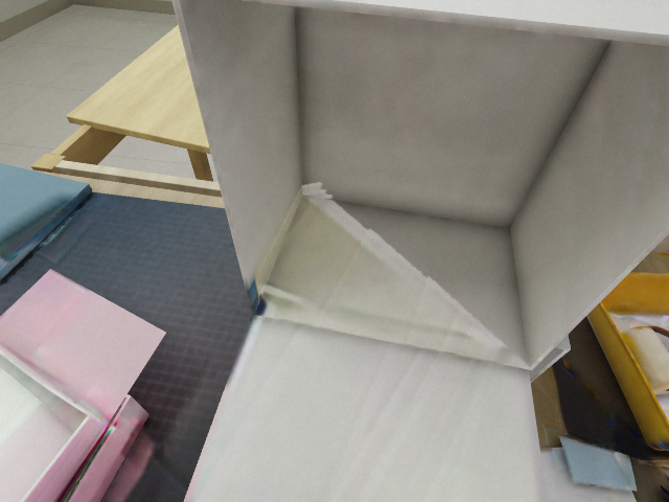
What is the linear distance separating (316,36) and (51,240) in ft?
1.432

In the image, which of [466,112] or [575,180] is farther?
[466,112]

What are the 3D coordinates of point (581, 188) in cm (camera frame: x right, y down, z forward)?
(11.6, -2.9, 17.9)

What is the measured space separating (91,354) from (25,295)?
0.098 meters

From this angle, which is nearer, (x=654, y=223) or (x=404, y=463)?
(x=654, y=223)

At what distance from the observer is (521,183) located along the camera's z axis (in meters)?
0.241

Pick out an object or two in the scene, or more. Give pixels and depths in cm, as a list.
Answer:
- pink rectangular sheet [67,341]: 32.4 cm

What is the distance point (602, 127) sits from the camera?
17.1cm

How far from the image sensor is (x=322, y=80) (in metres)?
0.218

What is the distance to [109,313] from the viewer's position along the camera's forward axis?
1.119 feet

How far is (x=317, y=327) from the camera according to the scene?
21.7cm

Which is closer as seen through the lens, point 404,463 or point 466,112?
point 404,463

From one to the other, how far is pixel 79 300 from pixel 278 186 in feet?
0.823

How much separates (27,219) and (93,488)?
34.7 centimetres

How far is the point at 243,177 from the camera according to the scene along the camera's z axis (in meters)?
0.165

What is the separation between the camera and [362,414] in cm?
18.7

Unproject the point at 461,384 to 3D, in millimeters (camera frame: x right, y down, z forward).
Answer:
(66, 70, 199)

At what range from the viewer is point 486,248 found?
0.839ft
